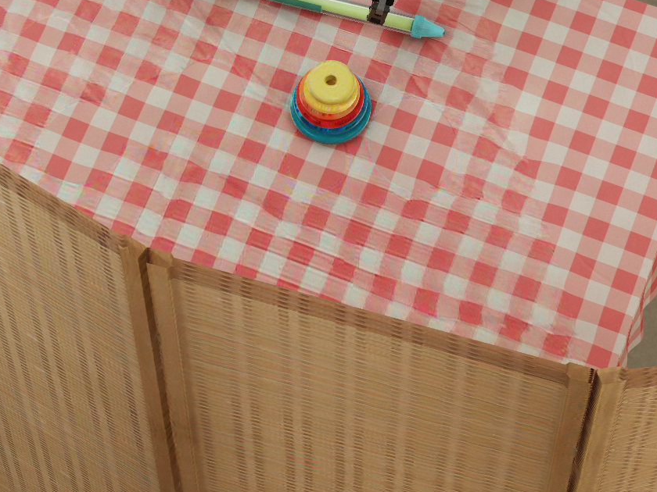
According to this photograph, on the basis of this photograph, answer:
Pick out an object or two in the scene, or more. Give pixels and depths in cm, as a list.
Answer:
- toy pump (341, 5): 439.0 cm
- pale yellow ring disc (315, 86): 427.3 cm
- teal ring disc (311, 133): 432.5 cm

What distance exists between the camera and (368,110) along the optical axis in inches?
170.93

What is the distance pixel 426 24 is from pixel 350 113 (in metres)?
0.191

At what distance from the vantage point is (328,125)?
169.30 inches

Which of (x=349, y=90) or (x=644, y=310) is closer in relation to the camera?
(x=349, y=90)

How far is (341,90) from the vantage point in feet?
14.011

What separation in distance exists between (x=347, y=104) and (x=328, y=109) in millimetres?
28

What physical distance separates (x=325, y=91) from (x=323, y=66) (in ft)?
0.132

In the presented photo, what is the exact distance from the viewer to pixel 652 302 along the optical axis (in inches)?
197.07

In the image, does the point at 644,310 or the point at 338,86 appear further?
the point at 644,310

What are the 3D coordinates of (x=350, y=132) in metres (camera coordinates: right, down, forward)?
(0.032, -0.166, 4.327)

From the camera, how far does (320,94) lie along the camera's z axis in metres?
4.268

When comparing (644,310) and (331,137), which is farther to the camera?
(644,310)

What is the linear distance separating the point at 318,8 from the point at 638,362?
95.1 centimetres

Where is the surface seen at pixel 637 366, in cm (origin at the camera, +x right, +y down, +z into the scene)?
(51.5, 20.2, 496.0)

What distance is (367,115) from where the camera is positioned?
170.83 inches

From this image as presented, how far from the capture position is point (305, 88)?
4289 mm

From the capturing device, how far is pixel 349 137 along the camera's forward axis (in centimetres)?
432.7
